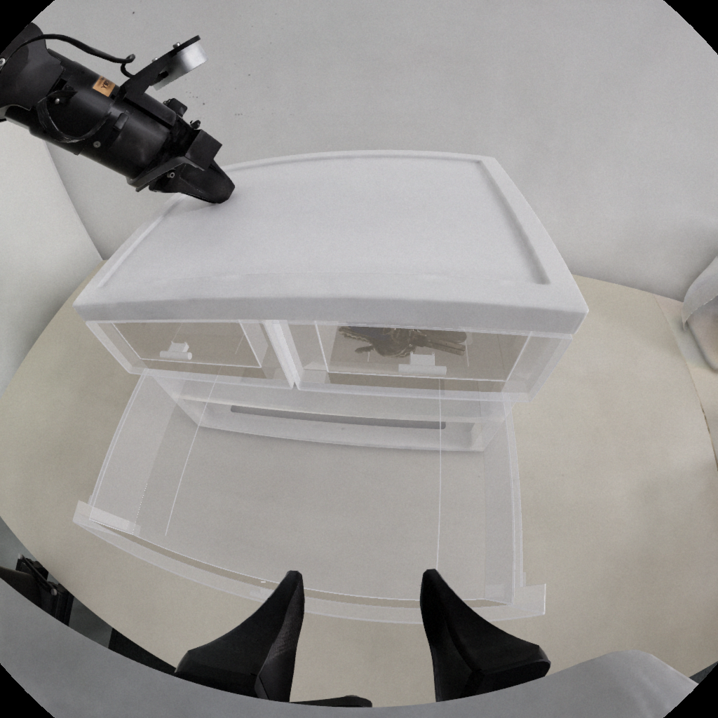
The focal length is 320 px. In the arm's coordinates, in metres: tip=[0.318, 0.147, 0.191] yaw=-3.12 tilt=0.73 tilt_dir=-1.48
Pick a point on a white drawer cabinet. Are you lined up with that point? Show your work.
White drawer cabinet: at (395, 325)
Spot straight below the gripper: (370, 580)
Gap right in the image ≈ 0.021 m
Gap up in the image ≈ 0.121 m
Image right, in the arm's axes = (cos(yaw), sin(yaw)) = (cos(-3.12), sin(-3.12)) = (-1.000, -0.022)
Image up, in the arm's axes = (-sin(yaw), cos(yaw)) = (0.022, -1.000)
Move = gap right × image right + gap up × image up = 0.021 × (-1.000, -0.022) + 0.121 × (0.022, -1.000) = (-0.018, -0.121) m
Target = tip + move = (0.318, 0.147) + (-0.018, -0.121) = (0.300, 0.026) m
Distance to move = √((-0.018)² + (-0.121)²) = 0.122 m
Lined up (within 0.02 m)? 0.122 ≥ 0.02, so no
